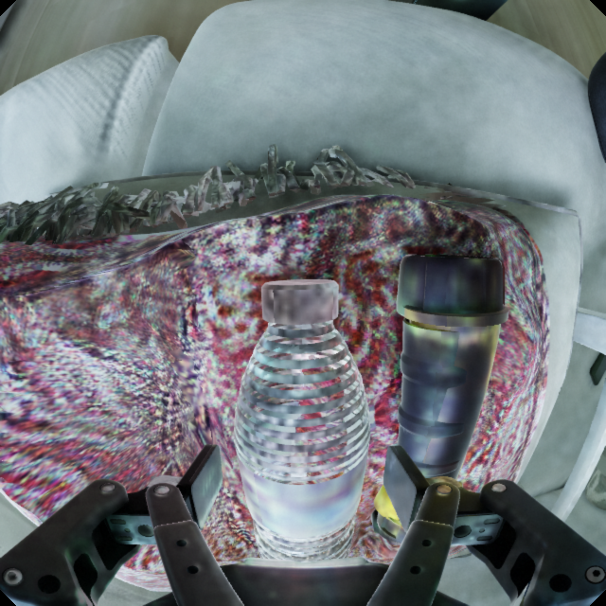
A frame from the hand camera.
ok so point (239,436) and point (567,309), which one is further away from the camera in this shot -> point (567,309)
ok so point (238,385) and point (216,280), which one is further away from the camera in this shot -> point (238,385)
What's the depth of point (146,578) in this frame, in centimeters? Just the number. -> 11.6
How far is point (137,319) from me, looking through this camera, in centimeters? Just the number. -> 10.1
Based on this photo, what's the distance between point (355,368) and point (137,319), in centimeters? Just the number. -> 8.9
